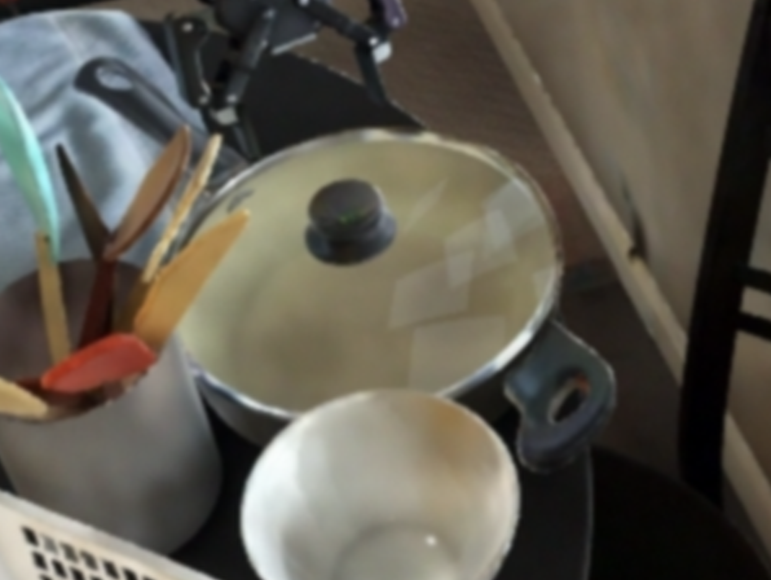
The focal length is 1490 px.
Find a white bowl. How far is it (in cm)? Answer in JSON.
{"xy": [438, 532], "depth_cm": 90.4}
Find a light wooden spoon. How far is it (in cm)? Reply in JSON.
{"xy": [21, 405], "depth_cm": 77.3}
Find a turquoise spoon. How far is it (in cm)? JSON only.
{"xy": [19, 151], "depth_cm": 91.4}
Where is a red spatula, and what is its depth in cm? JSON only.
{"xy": [125, 348], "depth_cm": 79.1}
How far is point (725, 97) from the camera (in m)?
1.498
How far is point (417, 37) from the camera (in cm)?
256.9
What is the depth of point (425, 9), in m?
2.629
